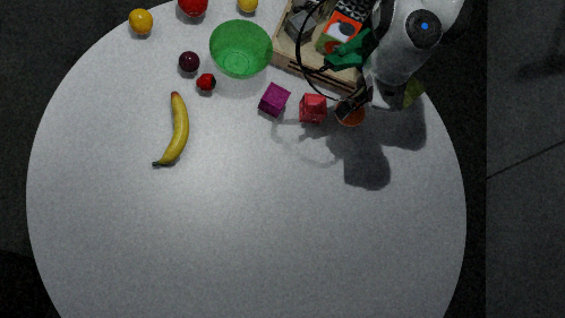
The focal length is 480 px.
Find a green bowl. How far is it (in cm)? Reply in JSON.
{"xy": [242, 42], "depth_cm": 121.3}
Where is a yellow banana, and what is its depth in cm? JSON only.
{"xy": [180, 108], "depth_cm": 109.5}
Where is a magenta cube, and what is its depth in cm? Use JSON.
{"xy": [270, 104], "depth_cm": 113.0}
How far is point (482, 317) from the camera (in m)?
1.811
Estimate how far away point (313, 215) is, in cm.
108.4
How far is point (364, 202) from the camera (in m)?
1.118
